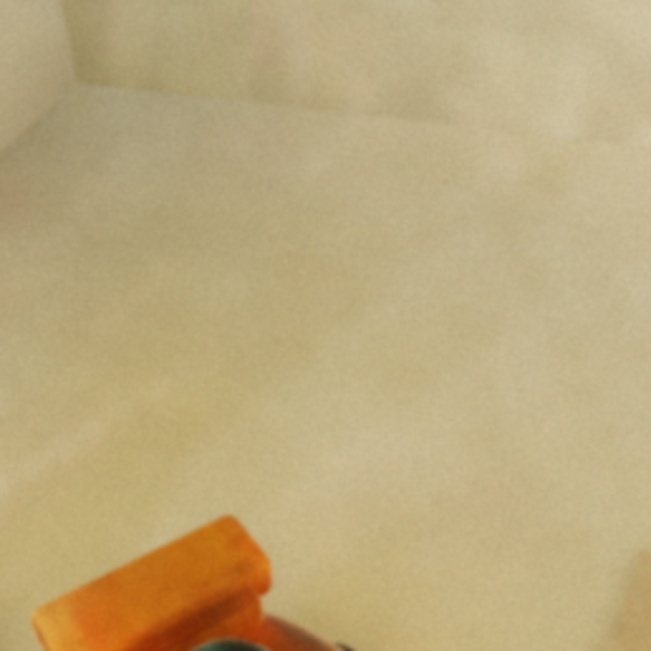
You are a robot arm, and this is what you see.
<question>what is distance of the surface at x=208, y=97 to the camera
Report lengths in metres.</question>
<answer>0.506 m</answer>
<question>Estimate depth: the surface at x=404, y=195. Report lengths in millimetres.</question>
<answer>424 mm</answer>
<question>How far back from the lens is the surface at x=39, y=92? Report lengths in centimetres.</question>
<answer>48.7 cm</answer>
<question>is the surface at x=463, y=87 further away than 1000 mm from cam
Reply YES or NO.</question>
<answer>NO</answer>
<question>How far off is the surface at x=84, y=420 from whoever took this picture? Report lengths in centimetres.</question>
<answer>31.4 cm</answer>
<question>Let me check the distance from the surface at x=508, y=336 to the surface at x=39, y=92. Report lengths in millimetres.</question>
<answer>277 mm</answer>
